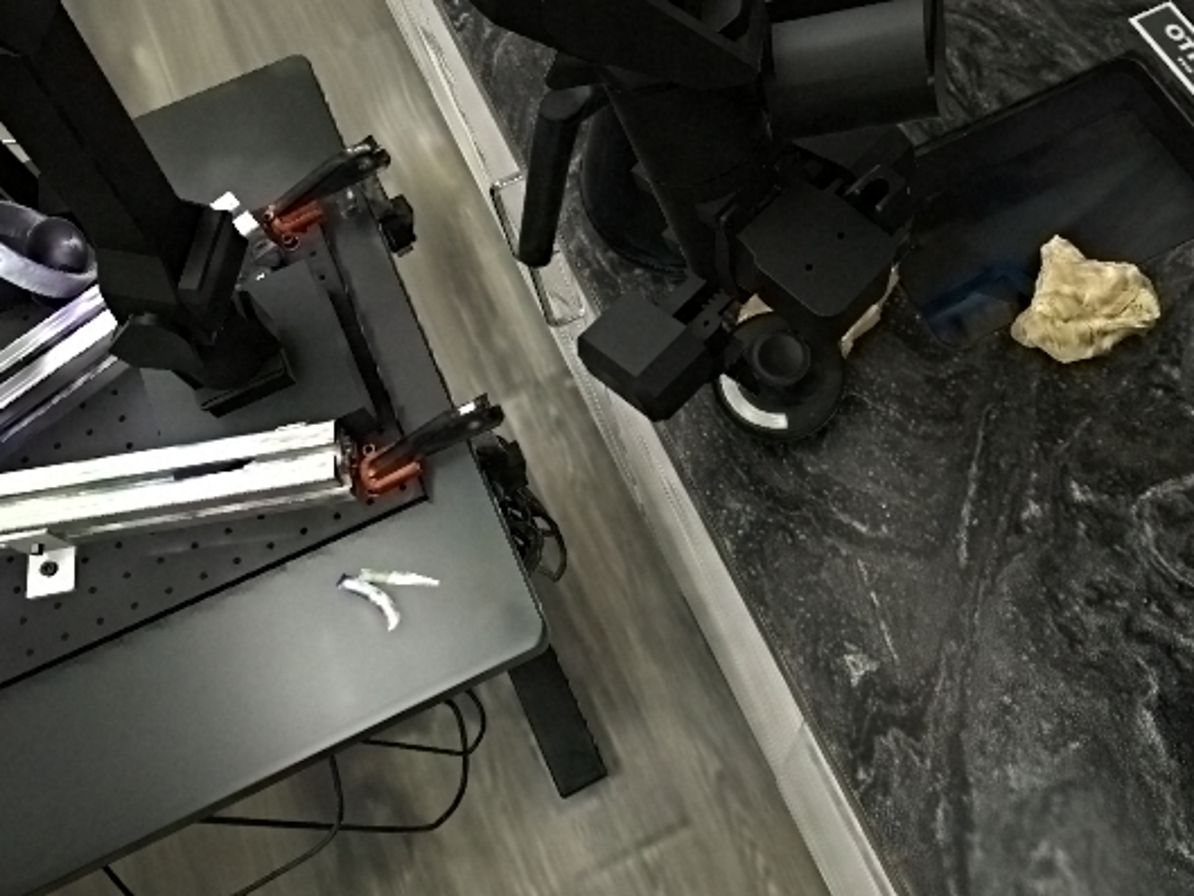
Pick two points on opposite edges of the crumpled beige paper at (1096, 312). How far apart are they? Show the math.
Real span ≈ 6.9 cm
Opposite edges: (1036, 288), (1146, 332)
Apparent span = √((1146 - 1036)² + (332 - 288)²) = 118 px
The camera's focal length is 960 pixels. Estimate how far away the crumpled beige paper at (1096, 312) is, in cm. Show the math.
Depth = focal length × real span / apparent span = 960 × 6.9 / 118 = 56.1 cm
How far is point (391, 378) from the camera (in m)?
0.75
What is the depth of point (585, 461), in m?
1.52
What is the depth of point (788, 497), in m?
0.57
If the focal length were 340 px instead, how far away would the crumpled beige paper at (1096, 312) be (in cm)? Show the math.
Depth = focal length × real span / apparent span = 340 × 6.9 / 118 = 19.9 cm
